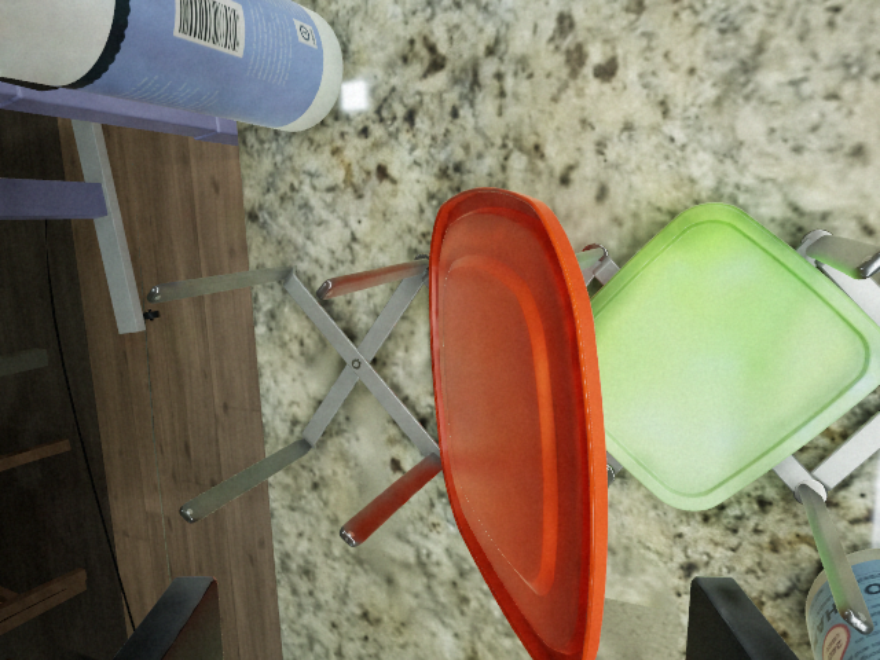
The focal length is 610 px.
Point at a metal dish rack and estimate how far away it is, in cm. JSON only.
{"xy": [345, 283], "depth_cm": 23.0}
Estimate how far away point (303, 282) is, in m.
0.347
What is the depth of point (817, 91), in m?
0.235
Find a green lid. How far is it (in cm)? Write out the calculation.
Position in the image: (743, 318)
Endpoints: (616, 460), (812, 264)
Size in the image = √((812 − 616)² + (460 − 264)²) = 277 px
Actual size ≈ 11.2 cm
Distance from the camera = focal length × actual size ÷ size in the image = 610 × 11.2 ÷ 277 = 24.7 cm
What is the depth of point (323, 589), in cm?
38.1
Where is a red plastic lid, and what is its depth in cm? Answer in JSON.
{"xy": [480, 270], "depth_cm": 21.8}
